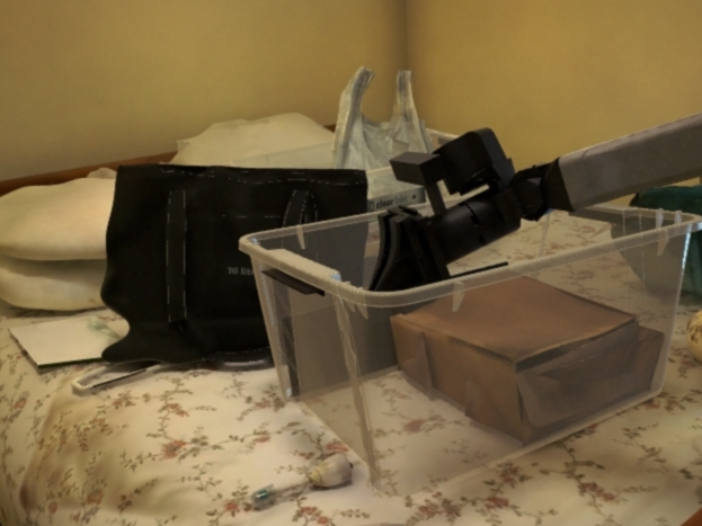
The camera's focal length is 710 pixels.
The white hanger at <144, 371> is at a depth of 118 cm.
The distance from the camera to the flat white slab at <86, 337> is 133 cm.
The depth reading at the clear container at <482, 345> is 79 cm.
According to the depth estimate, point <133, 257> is 120 cm from the camera.
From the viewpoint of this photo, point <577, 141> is 228 cm away.
